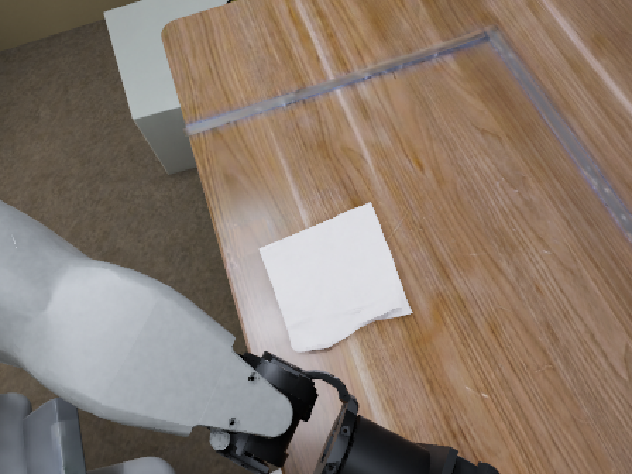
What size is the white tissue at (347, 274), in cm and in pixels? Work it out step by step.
True size: about 14.1 cm
Endpoints: (277, 302), (392, 258)
Size in the image = sqrt((392 - 277)^2 + (302 - 258)^2) = 123 px
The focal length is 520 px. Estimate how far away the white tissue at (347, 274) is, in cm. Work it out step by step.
Depth = focal length * true size / size in the image = 520 * 14.1 / 123 = 59.6 cm
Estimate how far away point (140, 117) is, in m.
1.454
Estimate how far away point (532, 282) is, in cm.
59.6
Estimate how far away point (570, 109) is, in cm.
69.4
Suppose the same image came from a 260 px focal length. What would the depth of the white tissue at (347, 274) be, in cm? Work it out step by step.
Depth = focal length * true size / size in the image = 260 * 14.1 / 123 = 29.8 cm
